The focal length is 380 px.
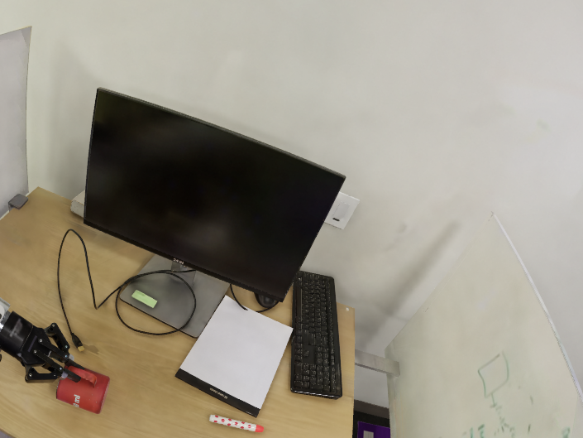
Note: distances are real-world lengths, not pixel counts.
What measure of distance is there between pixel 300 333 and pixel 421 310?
394mm

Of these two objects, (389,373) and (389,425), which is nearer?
(389,373)

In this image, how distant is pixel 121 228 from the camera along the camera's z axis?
0.82 metres

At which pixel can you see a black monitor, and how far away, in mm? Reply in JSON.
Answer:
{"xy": [199, 213], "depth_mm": 774}

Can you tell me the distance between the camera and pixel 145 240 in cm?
82.7

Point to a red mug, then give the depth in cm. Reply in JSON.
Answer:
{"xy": [90, 385], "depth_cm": 59.5}

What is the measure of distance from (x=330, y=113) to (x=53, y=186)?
1.03 metres

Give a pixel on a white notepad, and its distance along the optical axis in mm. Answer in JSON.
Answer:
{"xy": [218, 356], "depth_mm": 870}

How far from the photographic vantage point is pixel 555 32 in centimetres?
71.7

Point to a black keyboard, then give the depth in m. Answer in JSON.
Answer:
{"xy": [310, 331], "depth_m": 1.024}

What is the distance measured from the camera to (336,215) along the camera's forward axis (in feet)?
3.62

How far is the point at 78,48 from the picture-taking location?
2.978ft

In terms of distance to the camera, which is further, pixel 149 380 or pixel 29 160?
pixel 29 160

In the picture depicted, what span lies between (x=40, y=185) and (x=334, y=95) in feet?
3.65

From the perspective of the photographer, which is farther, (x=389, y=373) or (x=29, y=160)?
(x=29, y=160)

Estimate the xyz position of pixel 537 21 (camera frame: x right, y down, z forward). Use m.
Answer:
(0.619, -0.504, 0.715)

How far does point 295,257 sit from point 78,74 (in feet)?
2.78

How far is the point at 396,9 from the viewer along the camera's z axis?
0.78 meters

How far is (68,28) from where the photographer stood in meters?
0.87

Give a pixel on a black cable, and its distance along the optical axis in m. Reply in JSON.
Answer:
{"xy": [76, 340], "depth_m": 0.739}

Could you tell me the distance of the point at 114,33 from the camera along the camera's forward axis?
87.9 centimetres

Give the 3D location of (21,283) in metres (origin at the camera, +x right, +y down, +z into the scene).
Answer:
(-0.705, 0.161, 0.793)
